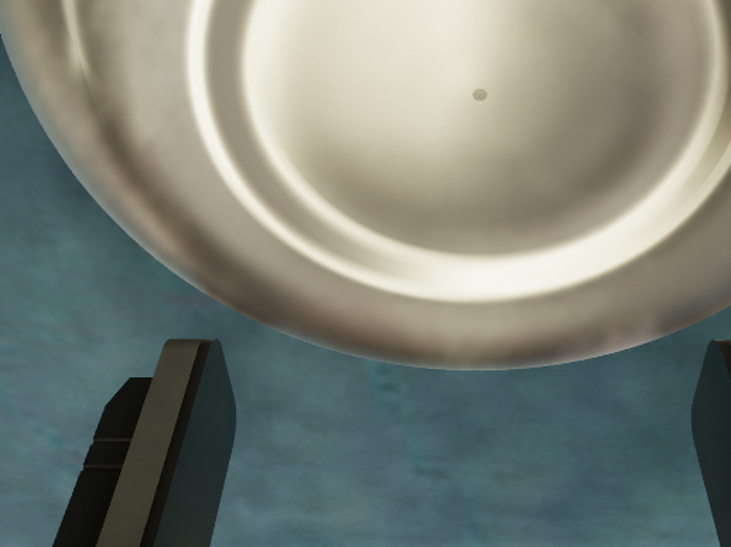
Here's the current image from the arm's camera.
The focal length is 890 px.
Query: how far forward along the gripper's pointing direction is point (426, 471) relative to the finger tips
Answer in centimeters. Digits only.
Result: 2.4
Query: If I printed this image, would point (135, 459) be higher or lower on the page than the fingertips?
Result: lower
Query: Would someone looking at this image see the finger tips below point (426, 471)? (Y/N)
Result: N
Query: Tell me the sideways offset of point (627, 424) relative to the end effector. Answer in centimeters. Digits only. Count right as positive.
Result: 3.4
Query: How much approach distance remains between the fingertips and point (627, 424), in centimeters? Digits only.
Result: 2.3
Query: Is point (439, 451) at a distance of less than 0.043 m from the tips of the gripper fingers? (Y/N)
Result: N
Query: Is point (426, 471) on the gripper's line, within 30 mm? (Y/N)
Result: N
